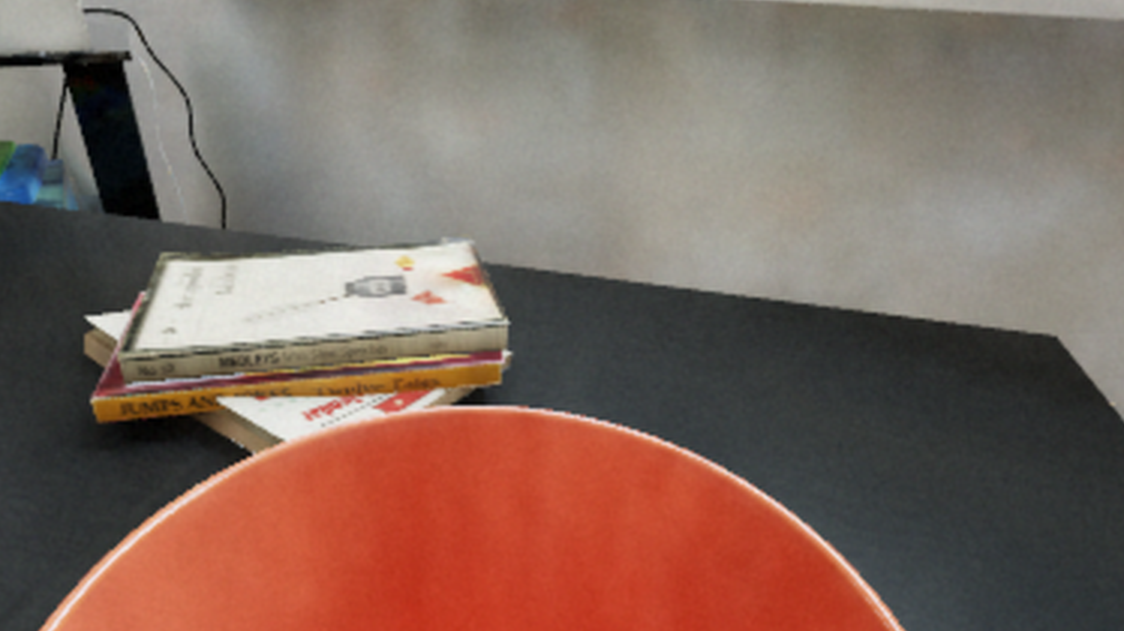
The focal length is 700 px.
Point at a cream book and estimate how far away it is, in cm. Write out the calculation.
Position in the image: (392, 286)
Edges: (132, 320), (492, 288)
Apparent size = sqrt((492 - 132)^2 + (320 - 288)^2) = 361 px
Physical size ≈ 17.6 cm
Distance = focal length * physical size / apparent size = 700 * 17.6 / 361 = 34.1 cm
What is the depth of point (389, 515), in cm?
9.4
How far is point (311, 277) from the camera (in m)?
0.380
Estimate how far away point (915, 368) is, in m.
0.385
